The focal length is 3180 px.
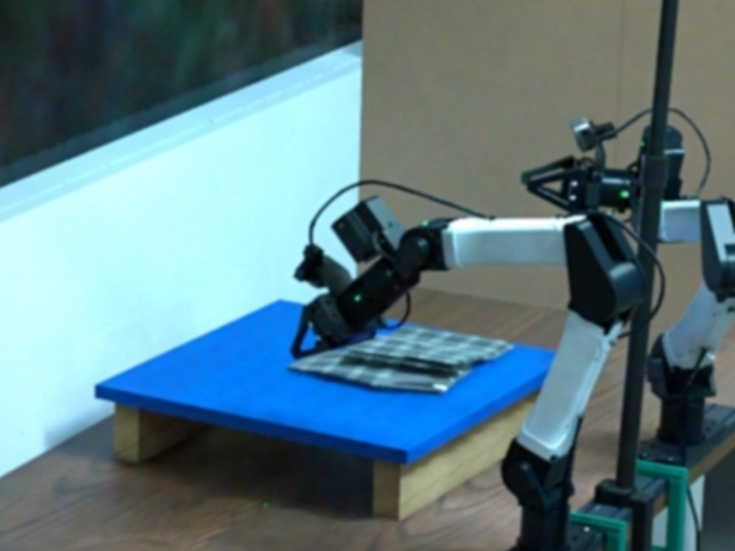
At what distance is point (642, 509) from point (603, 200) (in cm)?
50.4

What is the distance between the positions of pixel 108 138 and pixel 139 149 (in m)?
0.056

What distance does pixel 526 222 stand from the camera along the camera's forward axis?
3.935m

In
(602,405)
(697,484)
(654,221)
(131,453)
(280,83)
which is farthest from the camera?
(697,484)

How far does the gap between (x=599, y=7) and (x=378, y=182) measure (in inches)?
45.43

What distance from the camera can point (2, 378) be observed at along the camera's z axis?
430.2 centimetres

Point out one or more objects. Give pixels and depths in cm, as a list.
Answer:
- shirt (402, 370): 444.5 cm

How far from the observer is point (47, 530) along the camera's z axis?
4.144 metres

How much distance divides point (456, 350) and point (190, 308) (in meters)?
0.479

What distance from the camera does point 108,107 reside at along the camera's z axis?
15.043 ft

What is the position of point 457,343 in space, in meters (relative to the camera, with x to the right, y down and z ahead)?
(0.129, 0.098, 4.575)

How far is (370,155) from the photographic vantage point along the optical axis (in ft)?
17.179

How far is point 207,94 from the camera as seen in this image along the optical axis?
4858mm

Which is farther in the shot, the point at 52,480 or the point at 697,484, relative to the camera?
the point at 697,484

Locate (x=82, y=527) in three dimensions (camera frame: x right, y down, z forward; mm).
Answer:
(-373, 329, 4158)

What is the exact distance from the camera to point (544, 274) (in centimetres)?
515.2

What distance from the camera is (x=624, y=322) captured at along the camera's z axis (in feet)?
12.876

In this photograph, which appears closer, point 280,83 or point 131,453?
point 131,453
